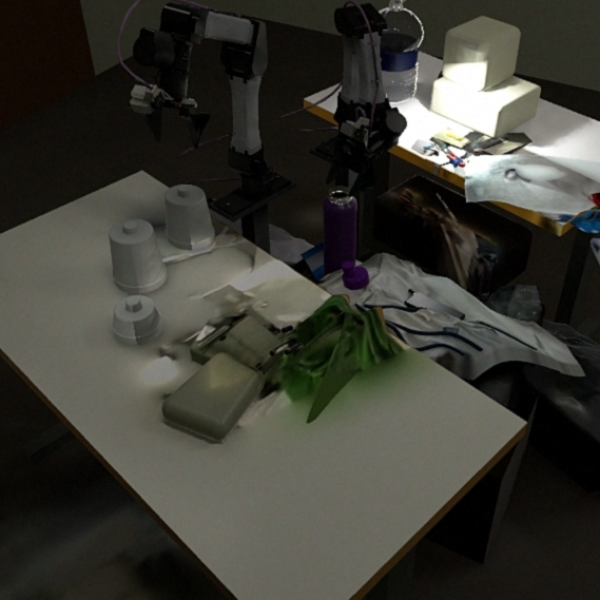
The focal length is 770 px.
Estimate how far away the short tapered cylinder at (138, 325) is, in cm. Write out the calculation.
Actual size ~ 10.4 cm
Edges: (138, 295), (138, 344)
Apparent size = 344 - 295 = 49 px
Depth = focal length * actual size / apparent size = 770 * 10.4 / 49 = 163.4 cm
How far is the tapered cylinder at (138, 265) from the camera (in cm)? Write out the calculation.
Actual size ~ 17.2 cm
Edges: (132, 219), (142, 293)
Apparent size = sqrt((142 - 132)**2 + (293 - 219)**2) = 75 px
Depth = focal length * actual size / apparent size = 770 * 17.2 / 75 = 176.6 cm
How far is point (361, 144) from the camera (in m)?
1.96
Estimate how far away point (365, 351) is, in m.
1.64
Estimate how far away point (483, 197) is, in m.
2.05
